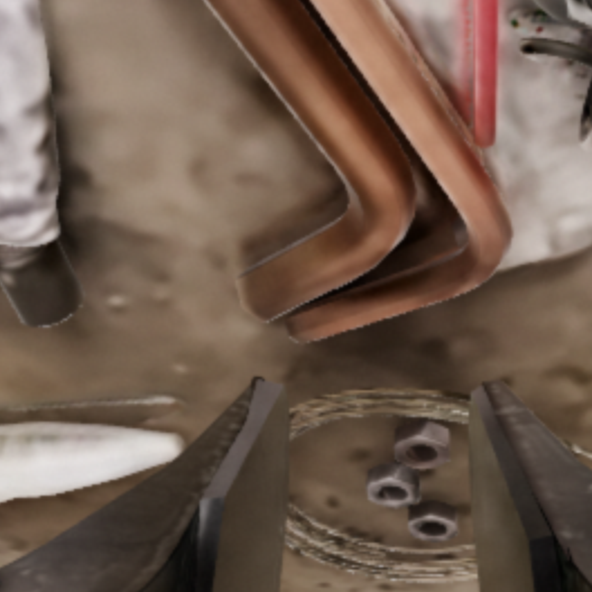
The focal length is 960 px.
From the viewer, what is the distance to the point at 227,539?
0.095 m

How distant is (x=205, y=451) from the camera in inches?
4.42

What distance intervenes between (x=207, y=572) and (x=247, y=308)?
106 mm

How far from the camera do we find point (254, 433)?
115mm

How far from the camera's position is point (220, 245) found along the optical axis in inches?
7.76

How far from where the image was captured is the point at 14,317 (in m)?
0.223

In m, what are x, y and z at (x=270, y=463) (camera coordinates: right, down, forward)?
(-0.003, 0.022, 0.127)

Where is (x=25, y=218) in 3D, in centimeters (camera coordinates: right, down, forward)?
(-4.9, -1.4, 17.9)

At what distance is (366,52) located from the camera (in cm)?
14.4

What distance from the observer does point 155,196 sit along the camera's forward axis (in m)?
0.190

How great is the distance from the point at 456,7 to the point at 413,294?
54 millimetres

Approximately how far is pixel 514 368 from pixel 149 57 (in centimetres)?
10.3

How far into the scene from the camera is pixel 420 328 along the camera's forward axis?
8.15 inches

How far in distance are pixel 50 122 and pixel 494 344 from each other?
0.330ft

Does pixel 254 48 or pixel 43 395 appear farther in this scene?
pixel 43 395

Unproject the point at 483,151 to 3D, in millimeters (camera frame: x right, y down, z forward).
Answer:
(33, -25, 170)

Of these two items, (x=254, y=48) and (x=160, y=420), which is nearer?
(x=254, y=48)

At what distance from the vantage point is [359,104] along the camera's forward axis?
0.157 m

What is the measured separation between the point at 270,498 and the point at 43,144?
8.0cm
